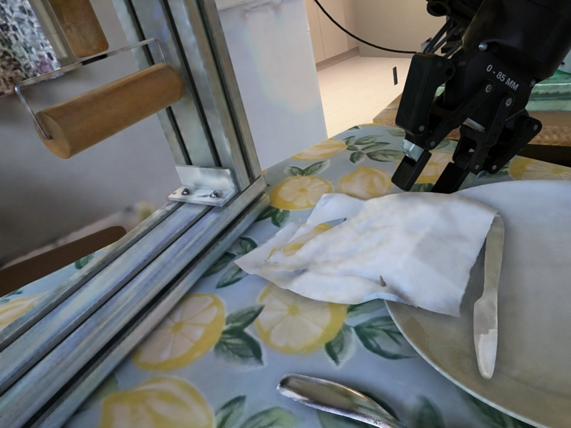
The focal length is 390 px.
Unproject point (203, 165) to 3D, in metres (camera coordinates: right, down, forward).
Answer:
(-0.084, -0.049, 0.399)

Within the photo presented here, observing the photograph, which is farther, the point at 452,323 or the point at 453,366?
the point at 452,323

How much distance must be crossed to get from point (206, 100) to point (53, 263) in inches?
36.49

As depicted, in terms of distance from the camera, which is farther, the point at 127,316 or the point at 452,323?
the point at 127,316

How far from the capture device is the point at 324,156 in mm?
519

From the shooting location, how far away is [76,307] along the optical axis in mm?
294

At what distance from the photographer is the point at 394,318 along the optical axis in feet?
0.78

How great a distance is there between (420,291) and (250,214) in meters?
0.20

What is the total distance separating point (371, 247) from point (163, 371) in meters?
0.18

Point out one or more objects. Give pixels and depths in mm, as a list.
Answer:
- metal utensil (317, 394): 232 mm
- knife (488, 350): 210 mm
- white napkin (345, 267): 293 mm

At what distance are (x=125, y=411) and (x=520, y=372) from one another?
0.24 metres

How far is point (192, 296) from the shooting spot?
13.34 inches

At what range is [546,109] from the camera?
534mm

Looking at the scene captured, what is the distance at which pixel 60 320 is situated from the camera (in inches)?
11.23

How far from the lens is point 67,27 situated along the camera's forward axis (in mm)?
261

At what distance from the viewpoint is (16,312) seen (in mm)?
376

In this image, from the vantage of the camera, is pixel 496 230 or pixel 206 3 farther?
pixel 206 3

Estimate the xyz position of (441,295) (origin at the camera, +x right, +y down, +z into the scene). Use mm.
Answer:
(101, 52, 252)
